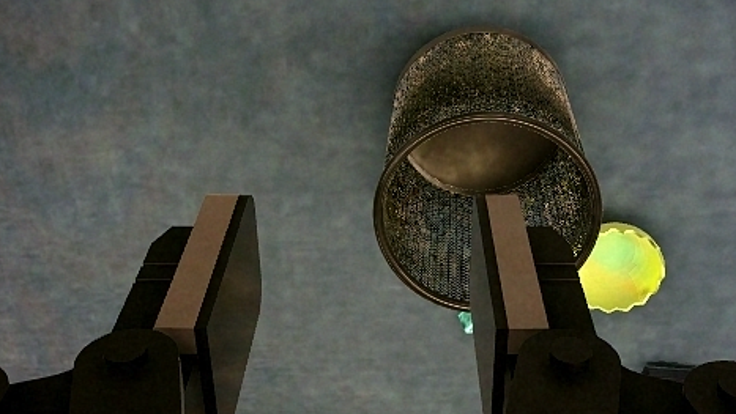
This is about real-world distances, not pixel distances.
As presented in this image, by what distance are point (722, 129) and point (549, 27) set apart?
0.099 m

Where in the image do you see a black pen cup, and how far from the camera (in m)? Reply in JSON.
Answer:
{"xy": [514, 109], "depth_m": 0.369}

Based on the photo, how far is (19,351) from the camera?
55.0 centimetres

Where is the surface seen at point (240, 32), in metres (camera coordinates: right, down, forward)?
(-0.057, -0.078, 0.451)

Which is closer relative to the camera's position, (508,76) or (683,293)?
(508,76)

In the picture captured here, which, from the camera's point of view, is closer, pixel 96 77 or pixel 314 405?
pixel 96 77

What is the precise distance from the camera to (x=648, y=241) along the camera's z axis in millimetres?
482

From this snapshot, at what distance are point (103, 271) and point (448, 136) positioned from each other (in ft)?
0.637

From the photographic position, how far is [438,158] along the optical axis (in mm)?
473

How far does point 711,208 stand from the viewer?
486 millimetres

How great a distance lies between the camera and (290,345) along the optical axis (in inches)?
21.27

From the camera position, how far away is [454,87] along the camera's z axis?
0.390 metres

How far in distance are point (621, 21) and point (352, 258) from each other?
0.177m

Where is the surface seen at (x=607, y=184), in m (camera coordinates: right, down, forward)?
(0.117, -0.011, 0.482)

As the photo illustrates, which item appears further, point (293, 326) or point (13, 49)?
point (293, 326)

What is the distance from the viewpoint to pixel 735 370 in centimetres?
11.1

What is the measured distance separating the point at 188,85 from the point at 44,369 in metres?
0.196

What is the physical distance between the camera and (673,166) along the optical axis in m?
0.475
